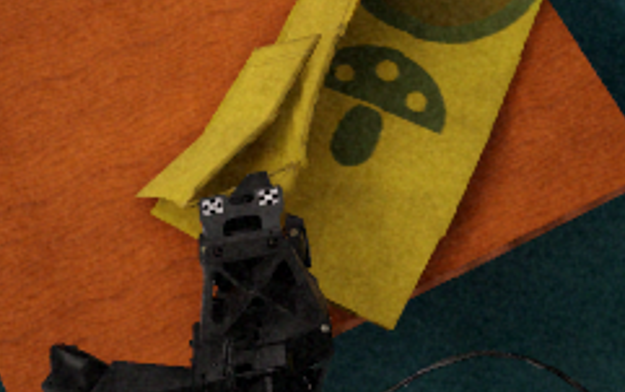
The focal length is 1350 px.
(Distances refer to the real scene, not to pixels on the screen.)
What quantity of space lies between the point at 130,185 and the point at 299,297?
0.685ft

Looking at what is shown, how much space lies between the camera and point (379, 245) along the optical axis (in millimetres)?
872

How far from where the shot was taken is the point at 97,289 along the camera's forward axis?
0.878 metres

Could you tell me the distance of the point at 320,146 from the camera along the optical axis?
0.899 metres

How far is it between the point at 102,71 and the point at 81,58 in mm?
18

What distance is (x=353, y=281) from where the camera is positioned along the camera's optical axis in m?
0.863

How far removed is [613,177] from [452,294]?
0.500 ft

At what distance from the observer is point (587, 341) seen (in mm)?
973

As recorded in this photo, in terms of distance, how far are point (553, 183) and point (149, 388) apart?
1.077 ft

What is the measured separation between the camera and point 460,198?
34.89 inches

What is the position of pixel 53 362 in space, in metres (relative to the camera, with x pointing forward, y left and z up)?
(0.715, 0.134, -0.085)

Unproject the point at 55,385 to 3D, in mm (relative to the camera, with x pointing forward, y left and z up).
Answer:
(723, 133, -98)

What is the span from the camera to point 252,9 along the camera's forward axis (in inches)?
37.62

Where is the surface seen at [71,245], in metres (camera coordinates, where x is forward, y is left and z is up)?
(0.889, 0.156, -0.031)

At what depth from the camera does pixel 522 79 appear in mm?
937

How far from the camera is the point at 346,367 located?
965 mm
